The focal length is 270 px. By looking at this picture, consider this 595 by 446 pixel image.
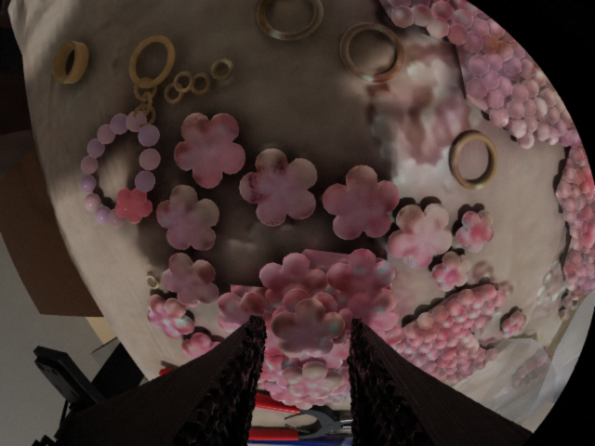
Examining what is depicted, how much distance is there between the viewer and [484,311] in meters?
0.104

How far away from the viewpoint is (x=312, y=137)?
0.297 ft

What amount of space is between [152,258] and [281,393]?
0.098 metres

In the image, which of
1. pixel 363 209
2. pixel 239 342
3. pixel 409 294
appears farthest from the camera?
pixel 409 294

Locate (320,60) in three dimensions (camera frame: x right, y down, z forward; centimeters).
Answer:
(0.8, -5.6, 8.0)

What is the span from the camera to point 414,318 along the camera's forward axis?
0.116 meters

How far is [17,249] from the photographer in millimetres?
348

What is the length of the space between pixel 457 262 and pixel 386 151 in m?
0.054

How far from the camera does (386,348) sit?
0.221 ft

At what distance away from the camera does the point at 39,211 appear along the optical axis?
30.8 cm

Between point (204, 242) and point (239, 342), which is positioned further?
point (204, 242)

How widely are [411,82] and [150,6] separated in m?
0.109

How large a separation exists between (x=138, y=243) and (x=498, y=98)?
16.3 cm

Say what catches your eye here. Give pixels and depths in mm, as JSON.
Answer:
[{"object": "small gold jump rings", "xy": [175, 85], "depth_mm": 82}, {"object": "large pink flower bead", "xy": [217, 157], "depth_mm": 87}]

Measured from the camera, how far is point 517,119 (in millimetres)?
73

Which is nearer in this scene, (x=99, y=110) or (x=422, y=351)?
(x=99, y=110)

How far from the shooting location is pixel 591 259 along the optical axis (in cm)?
8.6

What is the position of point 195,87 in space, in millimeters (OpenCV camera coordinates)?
(-38, -50, 86)
